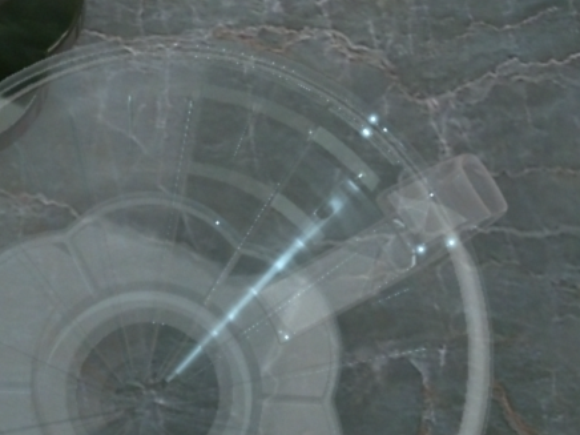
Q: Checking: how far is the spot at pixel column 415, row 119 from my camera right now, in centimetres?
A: About 28.9 cm
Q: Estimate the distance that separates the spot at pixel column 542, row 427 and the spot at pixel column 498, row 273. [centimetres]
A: About 4.1 cm
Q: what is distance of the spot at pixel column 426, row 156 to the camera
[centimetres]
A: About 28.6 cm
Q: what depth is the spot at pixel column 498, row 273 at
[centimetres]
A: About 27.9 cm
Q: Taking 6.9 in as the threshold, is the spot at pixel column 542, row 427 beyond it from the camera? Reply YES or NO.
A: YES
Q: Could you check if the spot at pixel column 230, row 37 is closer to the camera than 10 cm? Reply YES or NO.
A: NO
